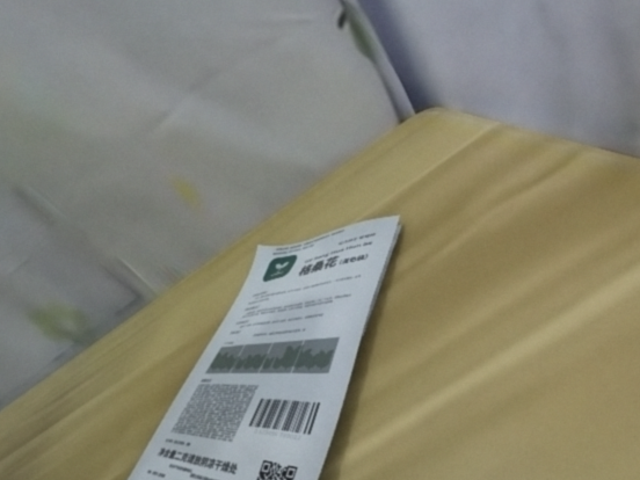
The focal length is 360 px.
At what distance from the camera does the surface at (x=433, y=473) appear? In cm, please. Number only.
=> 10.1
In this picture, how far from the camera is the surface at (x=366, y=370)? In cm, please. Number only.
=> 14.5
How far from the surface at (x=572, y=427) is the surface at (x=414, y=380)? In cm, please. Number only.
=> 5.1
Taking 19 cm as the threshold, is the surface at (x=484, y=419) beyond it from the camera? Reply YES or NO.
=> NO
